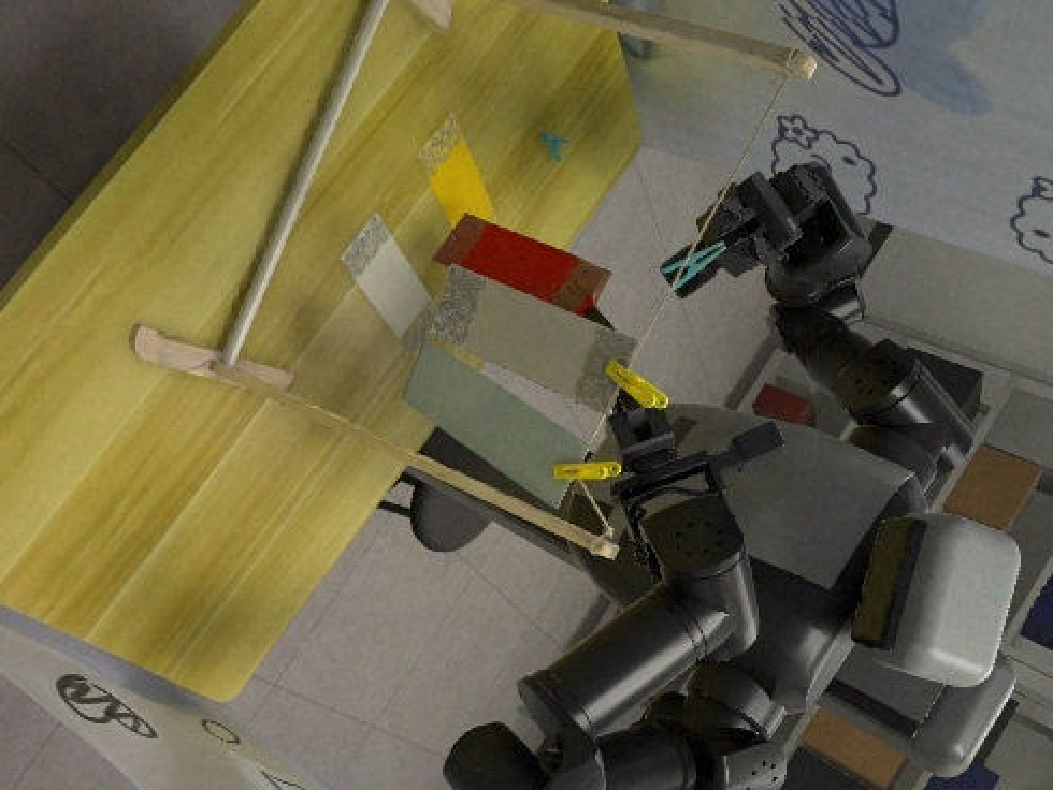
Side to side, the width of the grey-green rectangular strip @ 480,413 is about 6.8 centimeters.
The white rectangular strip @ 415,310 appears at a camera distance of 125.1 centimeters.
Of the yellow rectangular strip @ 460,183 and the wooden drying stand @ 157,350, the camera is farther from the yellow rectangular strip.
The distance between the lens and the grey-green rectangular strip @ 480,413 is 93.8 centimeters.
